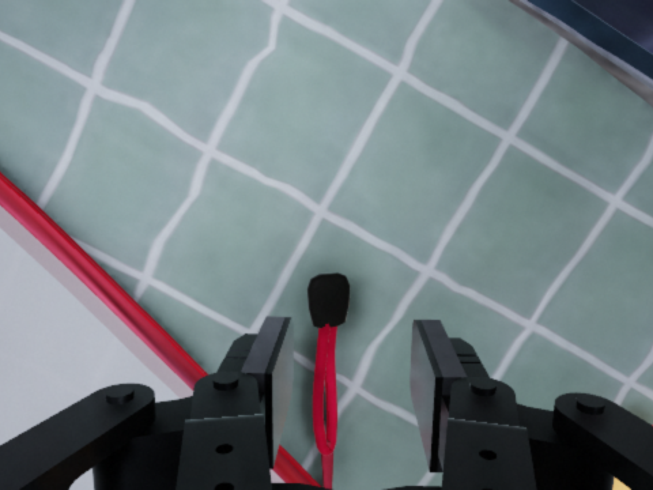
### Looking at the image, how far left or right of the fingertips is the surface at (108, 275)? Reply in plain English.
The sideways correction needed to align the end effector with the surface at (108, 275) is 7.6 cm to the left.

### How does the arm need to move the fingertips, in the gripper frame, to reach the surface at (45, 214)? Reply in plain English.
From the current fingertip position, the surface at (45, 214) is reached by moving 9.4 cm to the left, 3.2 cm up and 3.5 cm forward.

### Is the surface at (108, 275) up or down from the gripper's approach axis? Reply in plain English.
To aim directly at the surface at (108, 275), the end effector must shift, in its own frame, up.

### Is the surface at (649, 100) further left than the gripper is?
No.

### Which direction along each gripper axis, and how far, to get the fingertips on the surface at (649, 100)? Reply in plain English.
The hand-frame displacement from the fingertips to the surface at (649, 100) is 8.7 cm to the right, 6.6 cm up and 3.7 cm forward.

